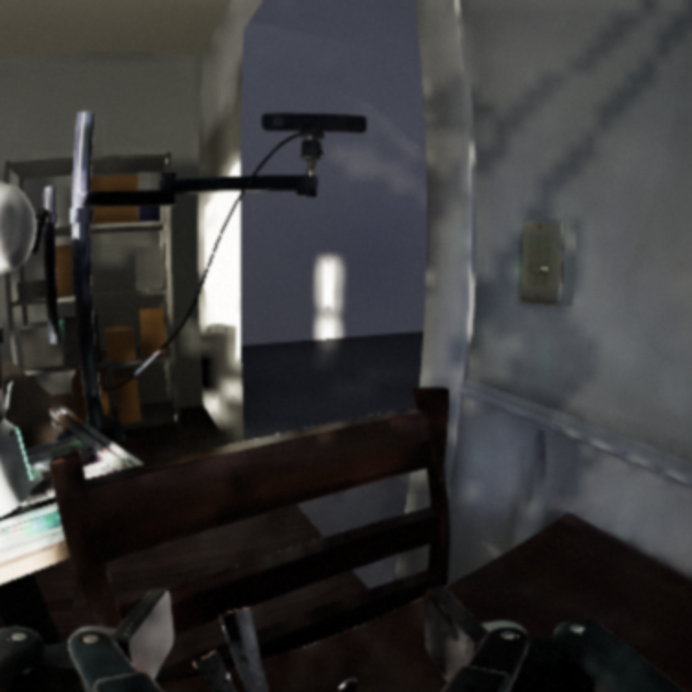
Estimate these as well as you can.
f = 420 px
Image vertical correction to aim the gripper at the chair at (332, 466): up
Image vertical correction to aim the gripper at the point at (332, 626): down
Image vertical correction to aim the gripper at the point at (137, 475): up
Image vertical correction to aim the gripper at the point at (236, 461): up
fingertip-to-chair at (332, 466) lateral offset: right: 0.039 m
